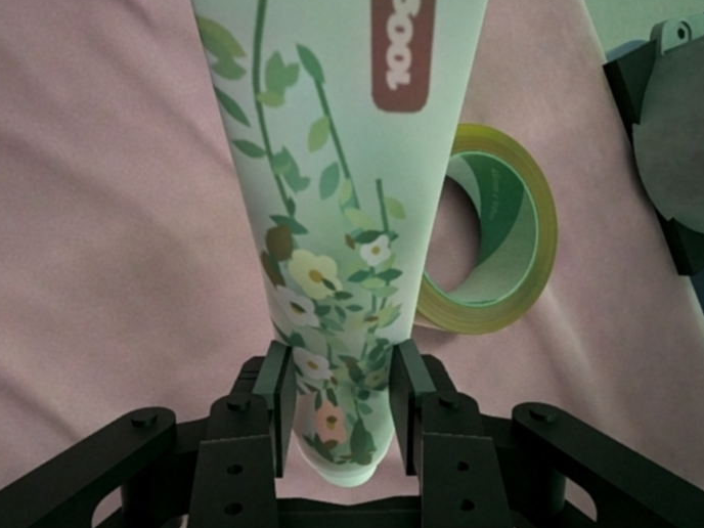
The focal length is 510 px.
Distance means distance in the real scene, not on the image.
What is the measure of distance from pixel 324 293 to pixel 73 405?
6.58 inches

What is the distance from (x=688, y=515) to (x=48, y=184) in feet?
0.816

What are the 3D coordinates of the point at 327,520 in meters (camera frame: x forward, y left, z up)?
(0.077, 0.004, -0.039)

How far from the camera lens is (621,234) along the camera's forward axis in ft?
1.200

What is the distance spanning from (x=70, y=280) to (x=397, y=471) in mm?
200

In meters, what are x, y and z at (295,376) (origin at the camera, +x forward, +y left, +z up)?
(0.153, 0.017, -0.034)

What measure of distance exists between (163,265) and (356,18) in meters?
0.188

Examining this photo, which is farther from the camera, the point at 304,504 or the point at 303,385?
the point at 303,385

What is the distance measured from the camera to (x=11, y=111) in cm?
21.9

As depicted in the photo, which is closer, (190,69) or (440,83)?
(440,83)

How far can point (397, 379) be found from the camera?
0.137 m

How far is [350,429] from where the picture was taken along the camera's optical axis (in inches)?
6.25

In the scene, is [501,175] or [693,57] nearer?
[501,175]

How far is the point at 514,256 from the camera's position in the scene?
0.286 metres

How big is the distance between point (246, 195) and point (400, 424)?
0.229 ft

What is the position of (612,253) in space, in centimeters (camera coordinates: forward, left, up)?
(36.2, -18.6, 0.8)

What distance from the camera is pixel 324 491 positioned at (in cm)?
27.6

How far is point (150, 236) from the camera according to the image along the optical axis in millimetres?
242

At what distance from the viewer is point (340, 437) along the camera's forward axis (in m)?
0.160

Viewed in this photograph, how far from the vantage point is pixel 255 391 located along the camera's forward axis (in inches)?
4.63

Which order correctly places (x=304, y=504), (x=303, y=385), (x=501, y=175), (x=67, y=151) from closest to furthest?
(x=304, y=504) → (x=303, y=385) → (x=67, y=151) → (x=501, y=175)

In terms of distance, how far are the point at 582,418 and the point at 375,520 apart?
0.320m

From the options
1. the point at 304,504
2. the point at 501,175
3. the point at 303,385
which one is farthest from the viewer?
the point at 501,175
